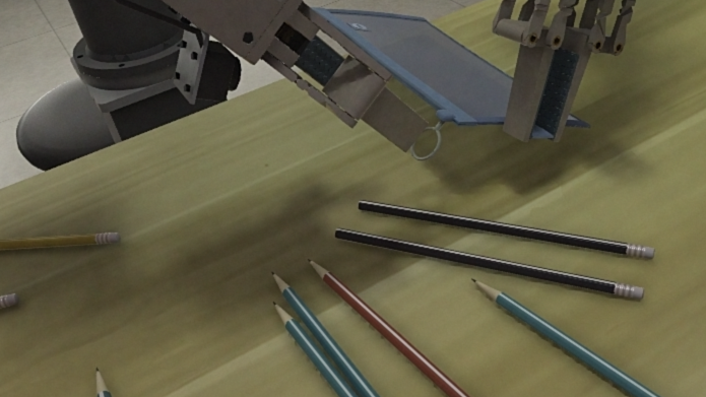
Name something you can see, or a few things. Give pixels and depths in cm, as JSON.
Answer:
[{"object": "black pencil", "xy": [444, 255], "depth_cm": 42.9}]

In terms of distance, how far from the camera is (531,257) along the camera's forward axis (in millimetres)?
425

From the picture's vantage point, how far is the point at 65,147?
3.820ft

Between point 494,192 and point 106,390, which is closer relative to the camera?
point 106,390

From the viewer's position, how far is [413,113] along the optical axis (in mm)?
385

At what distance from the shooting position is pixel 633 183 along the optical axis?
1.525 feet

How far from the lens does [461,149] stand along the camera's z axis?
1.712 feet

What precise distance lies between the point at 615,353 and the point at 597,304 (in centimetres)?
3.5

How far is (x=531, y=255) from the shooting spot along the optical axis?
1.399 ft

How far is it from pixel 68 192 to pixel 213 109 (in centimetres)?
13.8

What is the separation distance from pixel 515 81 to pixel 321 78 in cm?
11.9

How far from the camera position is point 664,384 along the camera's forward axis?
343mm

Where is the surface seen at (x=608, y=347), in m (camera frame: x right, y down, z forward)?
(0.133, 0.077, 0.365)

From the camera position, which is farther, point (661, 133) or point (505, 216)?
point (661, 133)

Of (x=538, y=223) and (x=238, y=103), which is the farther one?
(x=238, y=103)

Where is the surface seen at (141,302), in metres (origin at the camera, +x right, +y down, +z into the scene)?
(-0.130, 0.064, 0.444)

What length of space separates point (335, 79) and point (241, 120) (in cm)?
26.2

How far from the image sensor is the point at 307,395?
0.37 metres
